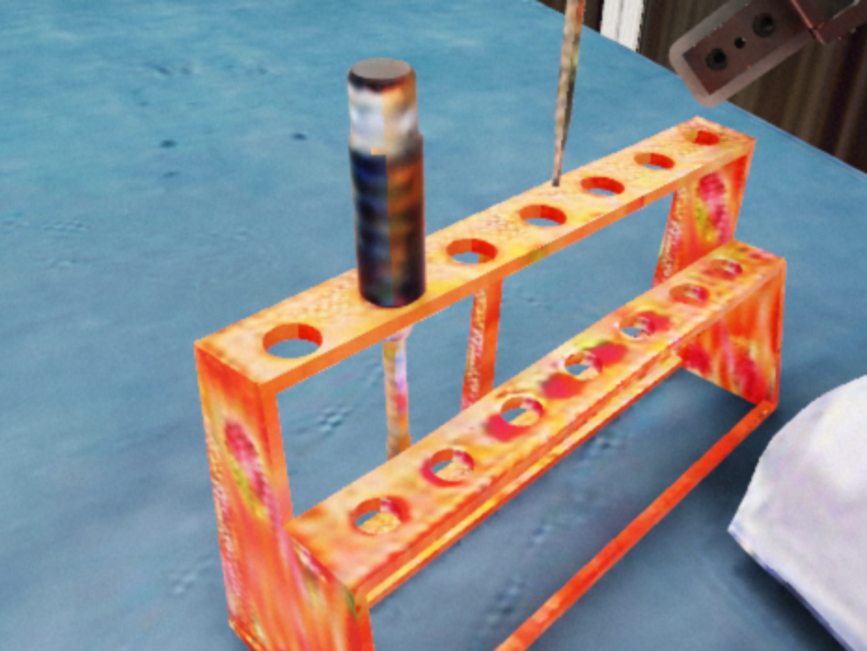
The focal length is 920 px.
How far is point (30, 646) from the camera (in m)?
0.221
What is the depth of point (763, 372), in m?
0.310
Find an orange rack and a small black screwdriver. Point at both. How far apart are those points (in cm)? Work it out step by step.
Orange rack: at (302, 577), depth ≈ 18.9 cm
Small black screwdriver: at (381, 180), depth ≈ 17.3 cm
Difference in the image plane ≈ 8.1 cm
Depth difference = 18.9 − 17.3 = 1.6 cm
Total distance = √(difference in the image plane² + depth difference²) = √(8.1² + 1.6²) = 8.3 cm
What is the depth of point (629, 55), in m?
0.607
